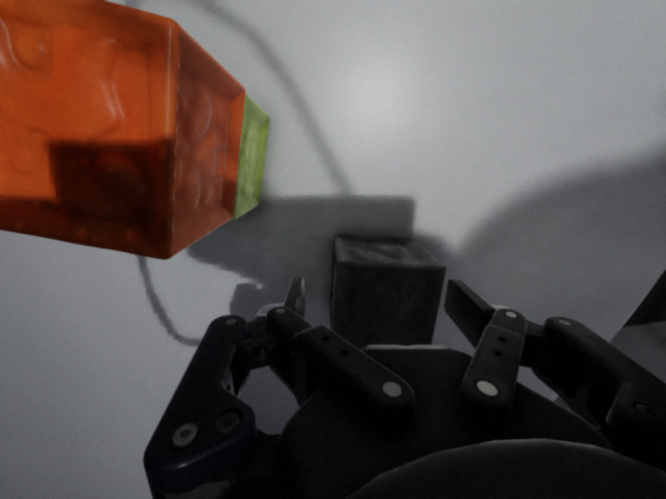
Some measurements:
Q1. I want to know how far point <561, 301> is from point <288, 411>. I need it in mm. Number only.
A1. 234

Q2. Quick one: depth of the green toy block near <252, 124>? I need it in mm. Number only.
A2. 133

Q3. Is point <121, 93> further away from the camera than point <421, 282>?
A3. nope

Q4. For my depth test, please say which of point <362, 372> and point <288, 411> is the farther object.
A4. point <288, 411>

